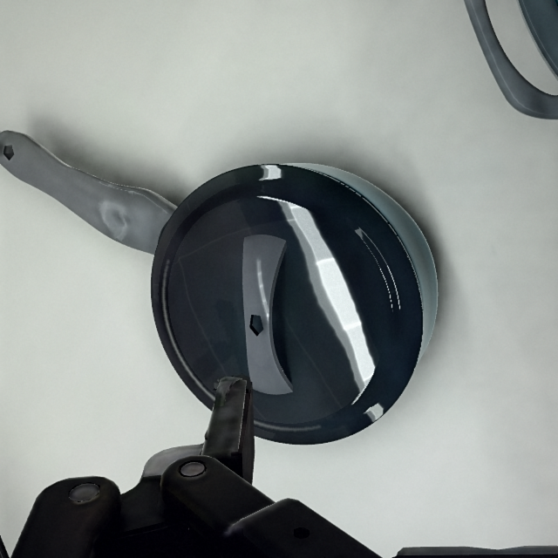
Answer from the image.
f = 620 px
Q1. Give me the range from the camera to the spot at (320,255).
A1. 224 mm.

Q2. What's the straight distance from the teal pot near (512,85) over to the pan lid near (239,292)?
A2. 128 mm.

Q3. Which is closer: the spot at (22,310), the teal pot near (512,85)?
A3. The teal pot near (512,85).

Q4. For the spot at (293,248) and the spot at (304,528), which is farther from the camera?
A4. The spot at (293,248).

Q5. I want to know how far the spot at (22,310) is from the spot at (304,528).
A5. 283 mm.

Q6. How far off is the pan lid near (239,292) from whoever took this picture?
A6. 239 mm.

